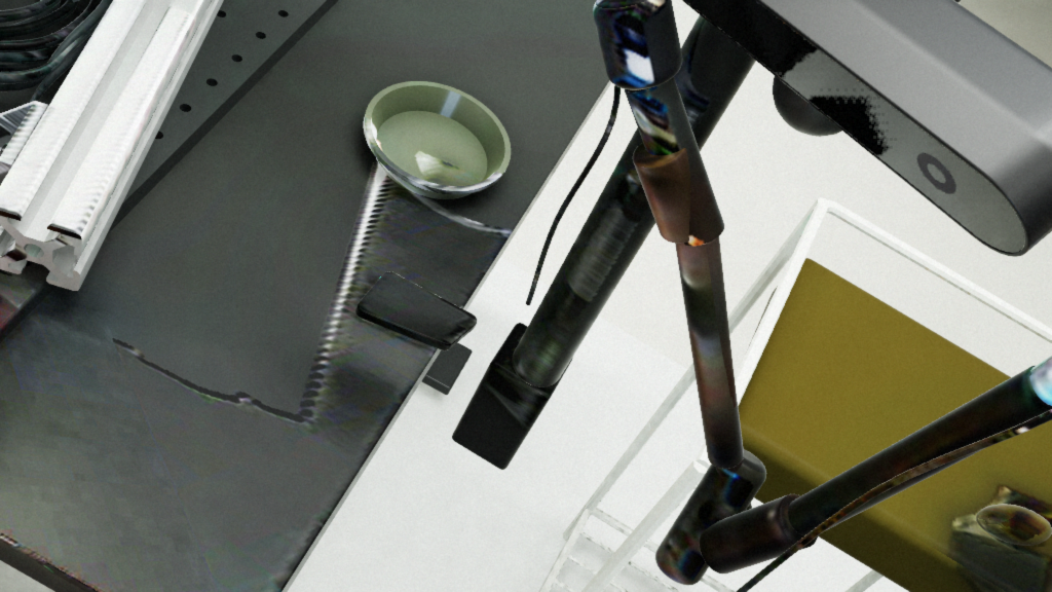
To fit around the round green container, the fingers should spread 8.2 centimeters.
